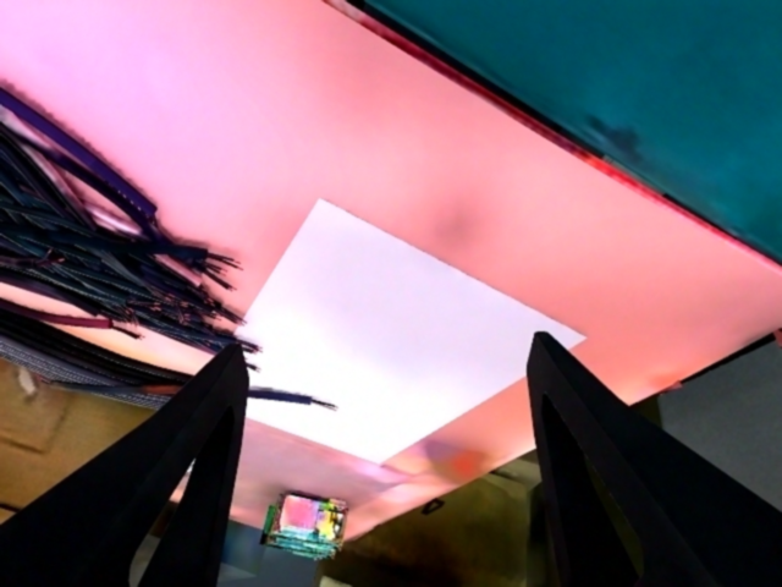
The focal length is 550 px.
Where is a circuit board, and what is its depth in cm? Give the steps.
Pixel: (326, 521)
Edges: (275, 511), (345, 526)
Span in pixels = sqrt((345 - 275)^2 + (526 - 511)^2) = 72 px
Physical span ≈ 8.9 cm
Depth = focal length * physical span / span in pixels = 550 * 8.9 / 72 = 68.0 cm
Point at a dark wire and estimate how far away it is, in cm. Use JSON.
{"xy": [99, 169], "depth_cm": 30.3}
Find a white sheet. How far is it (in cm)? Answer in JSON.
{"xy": [390, 368], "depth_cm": 42.8}
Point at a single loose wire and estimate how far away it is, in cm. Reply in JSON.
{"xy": [93, 389], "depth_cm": 46.5}
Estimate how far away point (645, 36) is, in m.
0.222
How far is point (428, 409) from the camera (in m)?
0.467
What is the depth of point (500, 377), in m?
0.414
